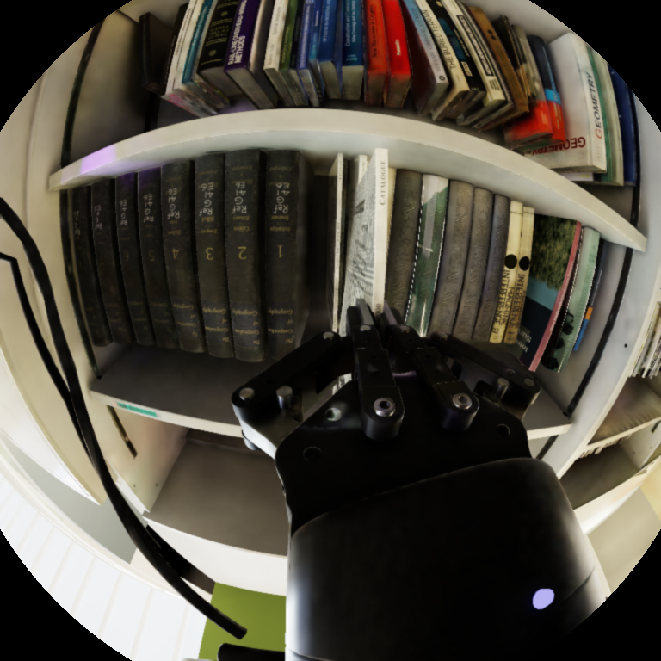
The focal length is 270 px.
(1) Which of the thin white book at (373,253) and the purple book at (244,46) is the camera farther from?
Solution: the purple book
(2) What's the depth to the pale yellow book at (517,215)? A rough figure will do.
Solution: 32 cm
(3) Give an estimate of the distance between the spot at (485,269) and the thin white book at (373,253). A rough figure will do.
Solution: 34 cm
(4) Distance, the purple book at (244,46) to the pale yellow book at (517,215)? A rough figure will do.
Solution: 49 cm
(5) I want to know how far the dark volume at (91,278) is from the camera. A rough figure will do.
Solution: 31 cm
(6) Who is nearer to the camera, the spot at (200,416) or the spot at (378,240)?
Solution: the spot at (378,240)
